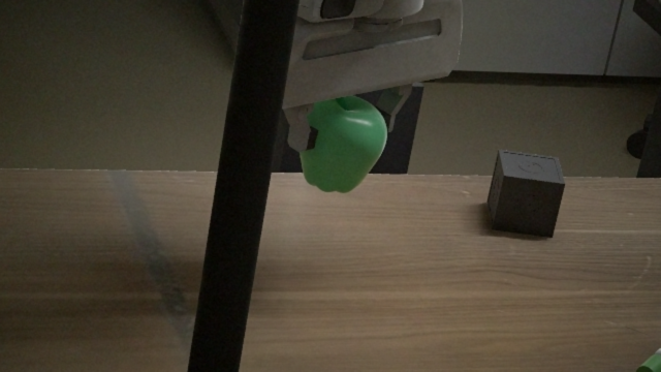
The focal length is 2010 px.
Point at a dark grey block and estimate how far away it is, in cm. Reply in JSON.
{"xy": [526, 189], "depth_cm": 174.6}
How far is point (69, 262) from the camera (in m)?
1.593
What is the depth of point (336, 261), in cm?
166.5
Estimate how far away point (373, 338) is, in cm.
156.4
